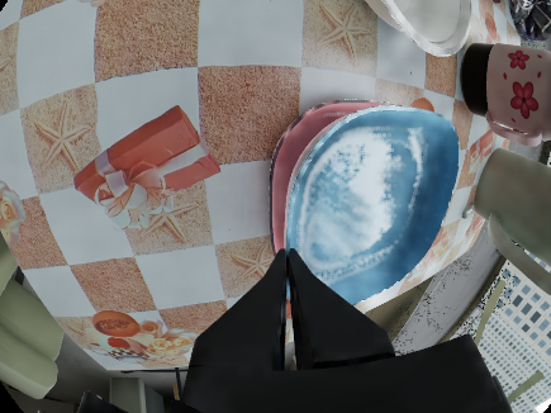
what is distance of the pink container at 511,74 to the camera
It's about 11.4 cm away.
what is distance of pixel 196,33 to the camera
It's about 10.6 cm away.
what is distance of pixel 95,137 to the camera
It's about 11.4 cm away.
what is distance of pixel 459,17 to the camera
It's about 10.5 cm away.
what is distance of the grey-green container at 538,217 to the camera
It's about 18.4 cm away.
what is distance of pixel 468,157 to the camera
It's about 25.4 cm away.
